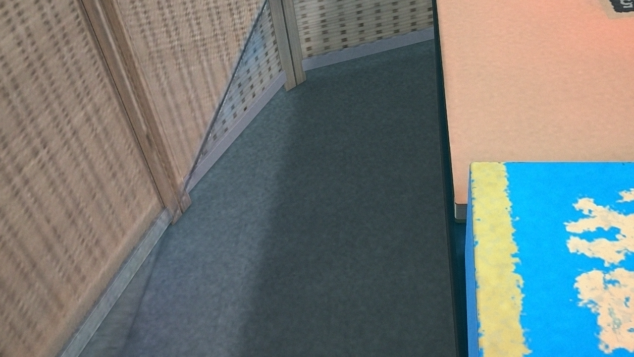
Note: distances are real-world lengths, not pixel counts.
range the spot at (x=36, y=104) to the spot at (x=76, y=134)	10 centimeters
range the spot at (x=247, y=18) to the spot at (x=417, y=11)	46 centimeters
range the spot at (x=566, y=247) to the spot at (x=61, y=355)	105 centimeters
